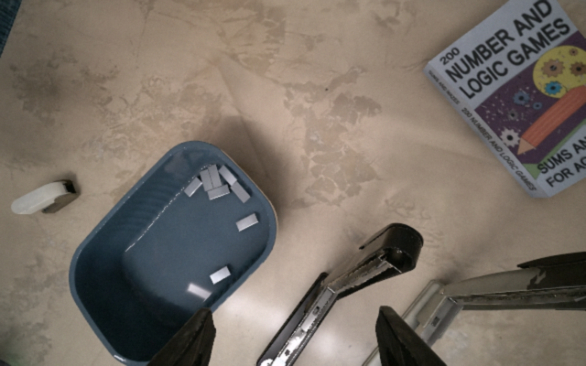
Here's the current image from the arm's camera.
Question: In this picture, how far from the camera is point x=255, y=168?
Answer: Approximately 0.321 m

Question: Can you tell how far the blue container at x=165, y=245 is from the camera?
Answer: Approximately 0.330 m

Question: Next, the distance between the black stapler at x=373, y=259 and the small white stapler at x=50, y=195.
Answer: Approximately 0.428 m

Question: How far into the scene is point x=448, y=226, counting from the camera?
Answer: Approximately 0.279 m

